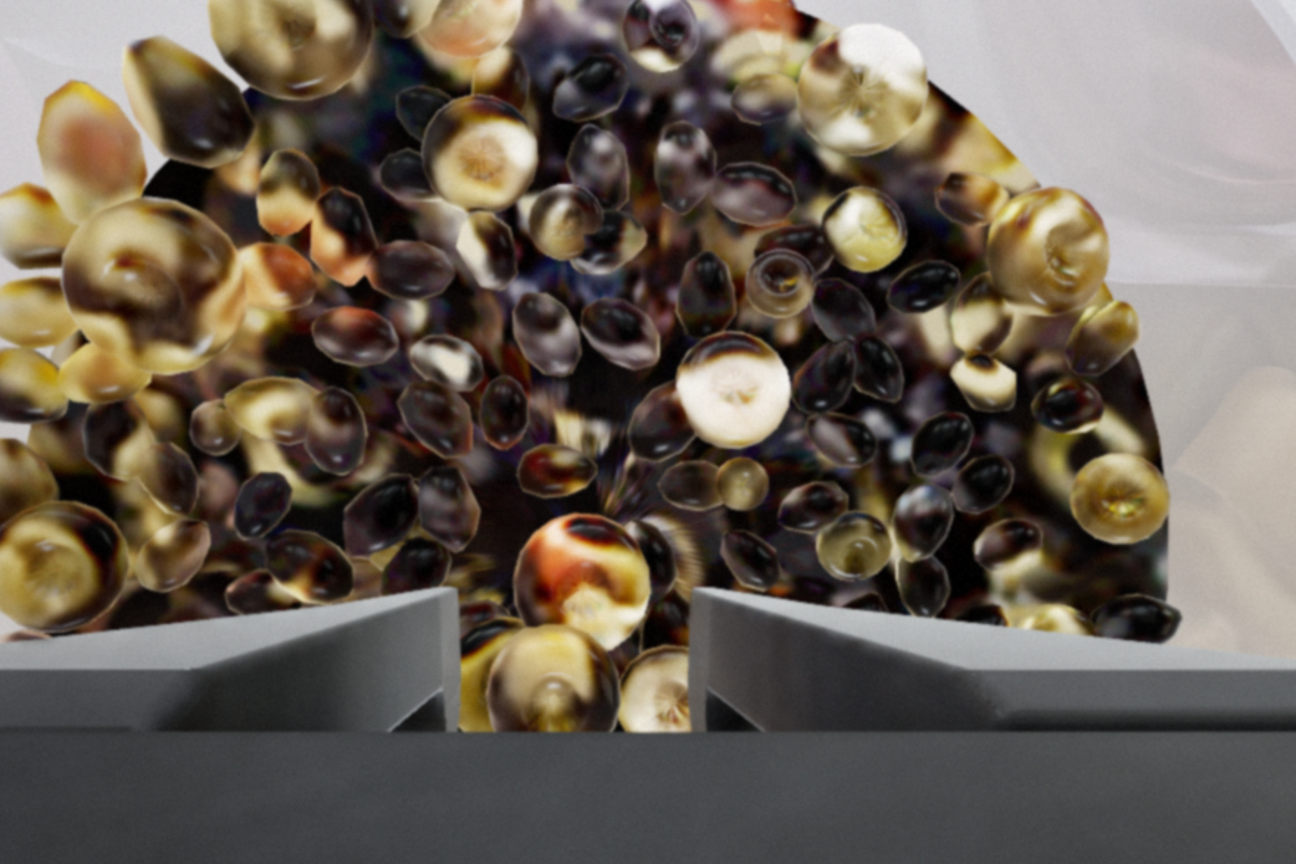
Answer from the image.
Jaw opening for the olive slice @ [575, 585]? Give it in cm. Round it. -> It measures about 2 centimetres.
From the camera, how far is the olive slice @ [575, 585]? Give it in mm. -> Estimated at 131 millimetres.
